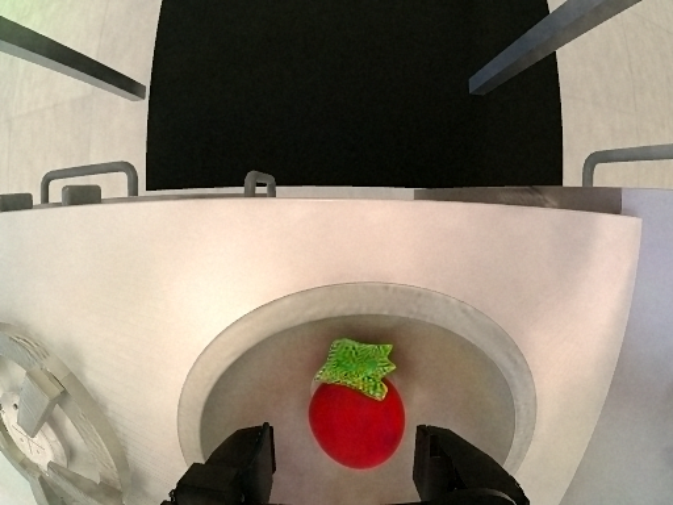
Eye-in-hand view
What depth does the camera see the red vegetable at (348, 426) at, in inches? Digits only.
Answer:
5
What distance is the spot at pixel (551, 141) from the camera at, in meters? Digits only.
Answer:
0.58
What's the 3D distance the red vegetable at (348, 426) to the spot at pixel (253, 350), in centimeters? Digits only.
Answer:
5
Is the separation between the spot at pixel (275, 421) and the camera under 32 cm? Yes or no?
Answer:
yes
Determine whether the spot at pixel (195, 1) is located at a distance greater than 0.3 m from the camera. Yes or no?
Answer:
yes
